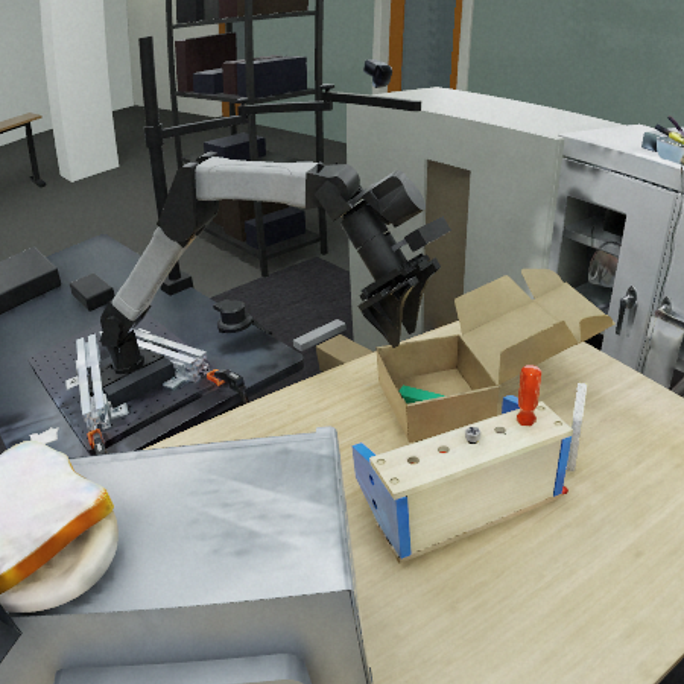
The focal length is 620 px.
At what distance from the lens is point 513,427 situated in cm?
74.7

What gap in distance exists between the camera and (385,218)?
88.9cm

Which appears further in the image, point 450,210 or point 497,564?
point 450,210

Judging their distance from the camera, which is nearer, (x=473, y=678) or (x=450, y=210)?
(x=473, y=678)

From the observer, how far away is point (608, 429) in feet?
2.982

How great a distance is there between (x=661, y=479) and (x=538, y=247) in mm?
1010

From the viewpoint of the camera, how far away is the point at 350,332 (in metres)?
2.811

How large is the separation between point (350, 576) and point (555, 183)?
1425mm

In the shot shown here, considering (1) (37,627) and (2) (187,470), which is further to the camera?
(2) (187,470)

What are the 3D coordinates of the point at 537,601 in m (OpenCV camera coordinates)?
(0.218, 0.300, 0.650)

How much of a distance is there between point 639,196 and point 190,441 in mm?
1181

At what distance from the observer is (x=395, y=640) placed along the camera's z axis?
630 millimetres

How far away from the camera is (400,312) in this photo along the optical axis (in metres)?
0.910

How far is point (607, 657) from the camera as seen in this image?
0.567m

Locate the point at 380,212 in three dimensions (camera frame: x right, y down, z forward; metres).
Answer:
(0.050, -0.186, 0.886)

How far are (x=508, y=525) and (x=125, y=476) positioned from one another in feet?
1.587

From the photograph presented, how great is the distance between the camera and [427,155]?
1.910 m

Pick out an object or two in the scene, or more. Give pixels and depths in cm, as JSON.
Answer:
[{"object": "dark grey box", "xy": [14, 277], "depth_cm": 168.4}, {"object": "cardboard box", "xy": [494, 327], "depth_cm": 103.7}]
